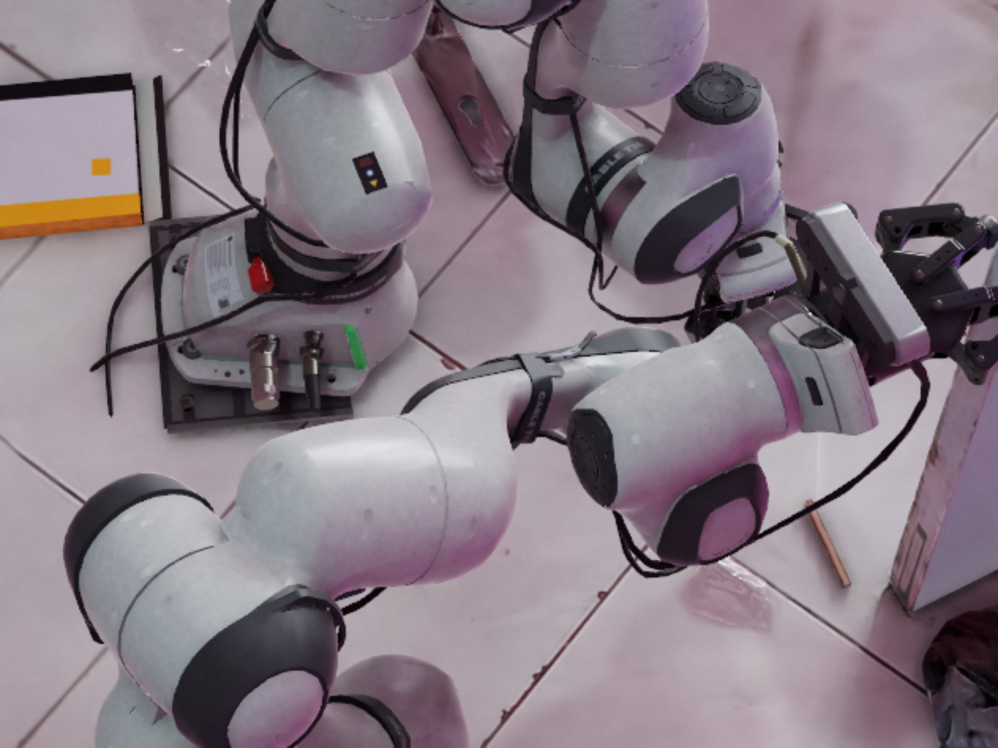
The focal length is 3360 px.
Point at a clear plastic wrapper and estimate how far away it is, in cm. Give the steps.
Position in the image: (706, 587)
Edge pixels: (690, 577), (773, 604)
Size in pixels = √((773 − 690)² + (604 − 577)²) = 87 px
Physical size ≈ 7.4 cm
Distance from the camera = focal length × physical size ÷ size in pixels = 3360 × 7.4 ÷ 87 = 285.8 cm
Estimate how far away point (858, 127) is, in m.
3.066
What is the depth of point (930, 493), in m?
2.665
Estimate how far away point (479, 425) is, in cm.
219.1
